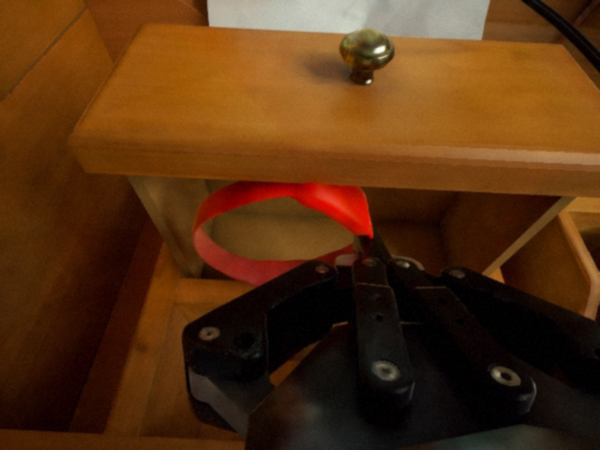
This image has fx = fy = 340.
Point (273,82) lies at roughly 13.5 cm from the camera.
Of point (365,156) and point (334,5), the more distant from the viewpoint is point (334,5).
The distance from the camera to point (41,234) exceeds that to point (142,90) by 11.5 cm.
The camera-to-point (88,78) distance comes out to 28.9 cm.
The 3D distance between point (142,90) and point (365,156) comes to 8.9 cm.
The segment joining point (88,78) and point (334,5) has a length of 21.5 cm.
